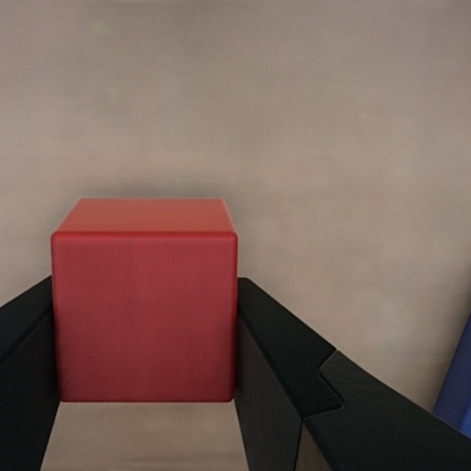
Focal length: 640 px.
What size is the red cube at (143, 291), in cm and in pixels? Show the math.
Actual size ~ 3.9 cm
Endpoints: (143, 197), (143, 403)
Apparent size = 403 - 197 = 206 px
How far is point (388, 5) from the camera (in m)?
0.14
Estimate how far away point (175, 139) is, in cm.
14.7
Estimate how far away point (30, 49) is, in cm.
14.2
